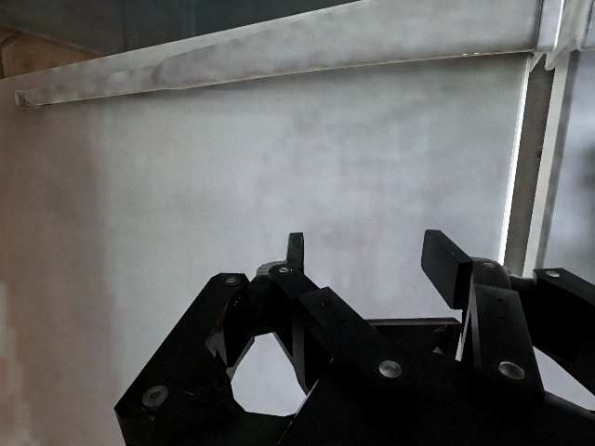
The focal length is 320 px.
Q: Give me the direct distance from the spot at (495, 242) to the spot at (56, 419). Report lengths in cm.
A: 66
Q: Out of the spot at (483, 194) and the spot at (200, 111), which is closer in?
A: spot at (483, 194)
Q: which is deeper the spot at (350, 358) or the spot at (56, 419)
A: spot at (56, 419)
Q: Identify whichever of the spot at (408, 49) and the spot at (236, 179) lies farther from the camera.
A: spot at (236, 179)
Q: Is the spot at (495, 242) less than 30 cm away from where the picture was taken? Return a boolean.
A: true
